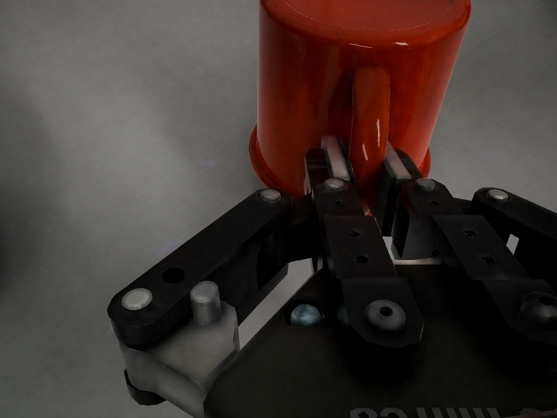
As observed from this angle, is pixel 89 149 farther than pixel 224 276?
Yes

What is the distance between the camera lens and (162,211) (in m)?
0.263

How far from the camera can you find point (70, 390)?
9.39 inches

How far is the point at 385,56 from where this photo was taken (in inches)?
5.61

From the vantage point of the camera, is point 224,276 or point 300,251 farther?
point 300,251

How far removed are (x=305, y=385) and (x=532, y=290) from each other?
0.043m

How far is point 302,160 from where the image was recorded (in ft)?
0.602

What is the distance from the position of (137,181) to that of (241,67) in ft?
0.329

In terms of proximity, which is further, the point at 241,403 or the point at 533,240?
the point at 533,240

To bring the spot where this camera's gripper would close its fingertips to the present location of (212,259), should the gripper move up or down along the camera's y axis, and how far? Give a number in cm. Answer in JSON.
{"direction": "down", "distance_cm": 3.0}

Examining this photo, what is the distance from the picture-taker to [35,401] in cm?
23.6

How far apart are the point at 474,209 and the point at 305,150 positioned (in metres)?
0.076

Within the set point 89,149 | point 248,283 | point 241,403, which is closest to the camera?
point 241,403

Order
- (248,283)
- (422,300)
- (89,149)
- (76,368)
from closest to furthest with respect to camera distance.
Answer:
(422,300) < (248,283) < (76,368) < (89,149)

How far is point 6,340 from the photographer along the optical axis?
0.242 metres

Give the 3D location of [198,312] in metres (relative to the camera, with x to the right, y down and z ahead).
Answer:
(-0.016, 0.021, 0.087)

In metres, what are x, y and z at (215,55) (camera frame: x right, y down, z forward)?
(-0.041, -0.101, 0.288)

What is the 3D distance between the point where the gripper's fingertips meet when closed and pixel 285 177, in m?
0.038

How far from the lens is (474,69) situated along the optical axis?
0.971 ft

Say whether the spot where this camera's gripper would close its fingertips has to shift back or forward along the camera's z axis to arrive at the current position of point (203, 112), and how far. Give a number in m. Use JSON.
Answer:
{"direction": "forward", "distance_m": 0.110}

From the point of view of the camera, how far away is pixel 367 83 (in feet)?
0.462

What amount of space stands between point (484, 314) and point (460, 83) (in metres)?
0.251

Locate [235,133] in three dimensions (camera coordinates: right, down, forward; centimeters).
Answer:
(-2.7, -4.8, 27.7)

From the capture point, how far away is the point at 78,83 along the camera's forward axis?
0.915 feet

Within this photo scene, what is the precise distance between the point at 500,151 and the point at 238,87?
17.4 cm

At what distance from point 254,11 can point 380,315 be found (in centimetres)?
27.5

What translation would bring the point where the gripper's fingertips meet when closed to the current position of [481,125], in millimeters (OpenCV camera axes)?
(105, -35, 119)
